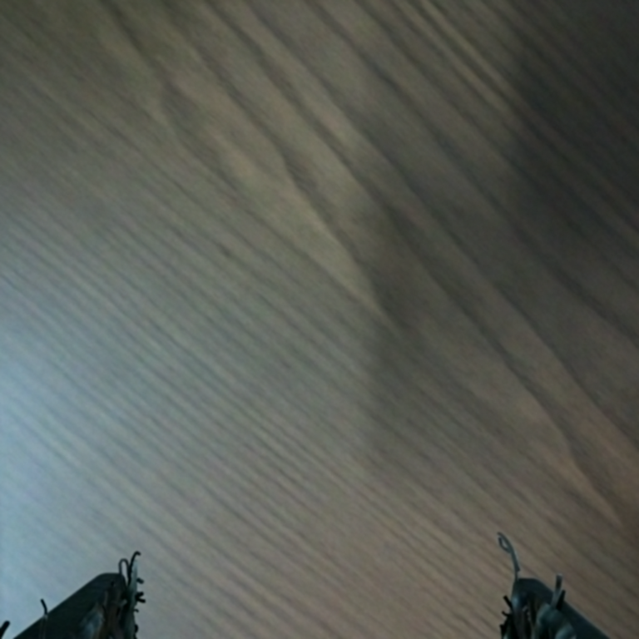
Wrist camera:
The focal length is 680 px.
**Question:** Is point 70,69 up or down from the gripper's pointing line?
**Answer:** Up

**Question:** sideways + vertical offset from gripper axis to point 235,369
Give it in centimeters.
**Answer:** 3.0 cm to the left / 2.8 cm down

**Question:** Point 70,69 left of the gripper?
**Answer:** Yes

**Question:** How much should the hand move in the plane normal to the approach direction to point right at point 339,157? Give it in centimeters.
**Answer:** 0.3 cm to the right / 3.5 cm up

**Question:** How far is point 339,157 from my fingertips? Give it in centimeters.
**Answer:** 16.5 cm

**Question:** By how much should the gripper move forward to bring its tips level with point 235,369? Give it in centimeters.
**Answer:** 12.9 cm

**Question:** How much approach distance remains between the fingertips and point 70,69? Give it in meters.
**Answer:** 0.157 m

